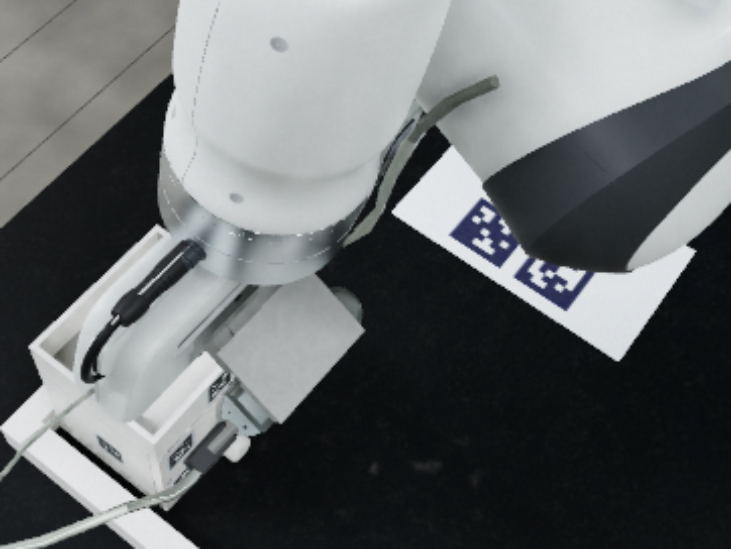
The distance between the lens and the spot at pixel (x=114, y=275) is 59.4 cm.
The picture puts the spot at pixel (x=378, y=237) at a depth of 77.3 cm.
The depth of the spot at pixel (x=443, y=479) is 67.5 cm.
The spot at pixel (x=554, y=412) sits 71.1 cm from the camera.
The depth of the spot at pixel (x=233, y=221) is 37.5 cm.
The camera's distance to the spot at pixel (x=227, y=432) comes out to 42.9 cm.
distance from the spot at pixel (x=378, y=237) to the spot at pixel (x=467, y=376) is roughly 13.3 cm
